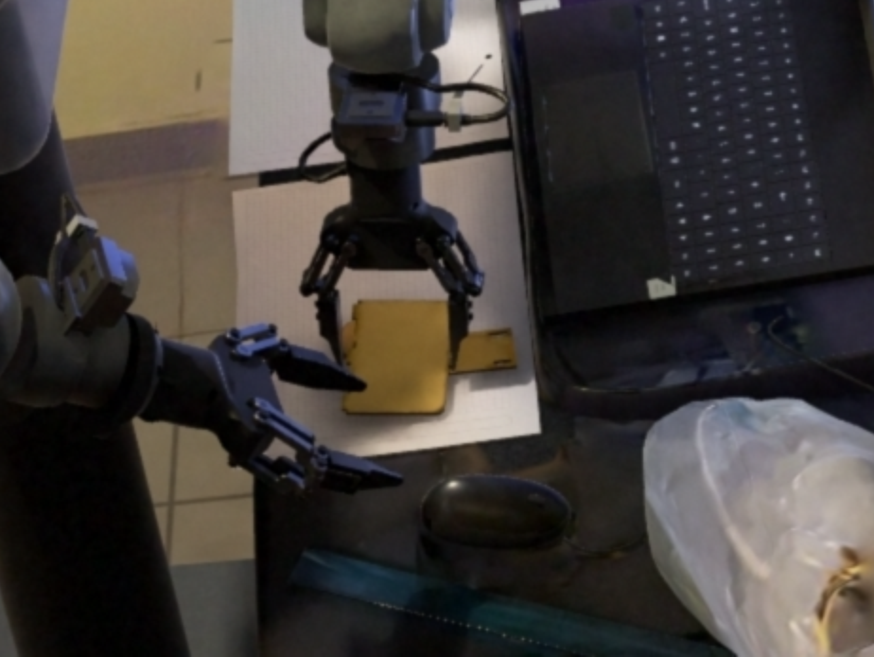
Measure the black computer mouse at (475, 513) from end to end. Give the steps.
Physical size: about 10.2 cm
Edge pixels: (420, 513), (571, 513)
Apparent size = 571 - 420 = 151 px
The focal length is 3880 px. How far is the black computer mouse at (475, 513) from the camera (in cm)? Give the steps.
Distance = focal length * physical size / apparent size = 3880 * 10.2 / 151 = 262.1 cm
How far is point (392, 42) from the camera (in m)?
2.521
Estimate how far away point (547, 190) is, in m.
2.818
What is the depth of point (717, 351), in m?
2.665
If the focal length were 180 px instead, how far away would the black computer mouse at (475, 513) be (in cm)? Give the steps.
Distance = focal length * physical size / apparent size = 180 * 10.2 / 151 = 12.2 cm
